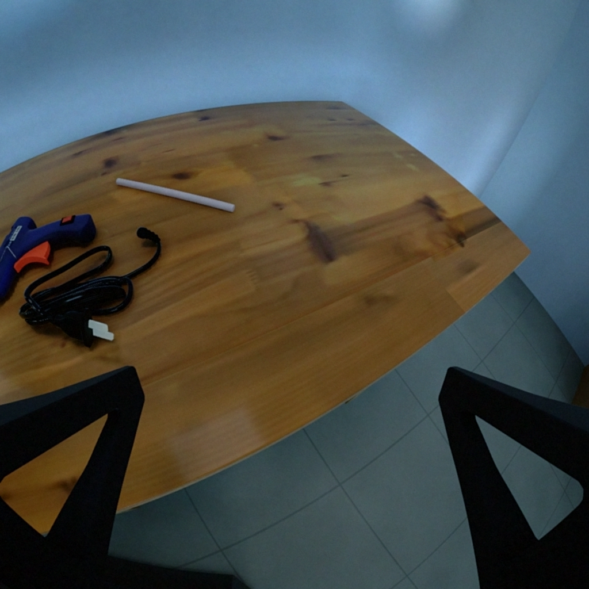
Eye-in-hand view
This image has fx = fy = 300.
For the fingers to line up with the white glue stick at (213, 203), the hand should shift 3 in to the left.
The axial distance from the jaws to the black power cord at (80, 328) is 3 in.
Seen from the gripper's frame, the fingertips reach the blue glue gun by moving 10 in to the left, 1 in up and 5 in forward.
Relative to the gripper, the black power cord is on the left.
The fingertips would come level with the white glue stick after a forward move of 9 in.
Measured from the fingertips in the gripper frame, the point at (21, 256) lies 10 in to the left, 1 in up and 5 in forward.
Compared with the fingertips, the point at (1, 211) sits off to the side by 15 in to the left.
The distance from the camera to the point at (1, 211) is 9 in.
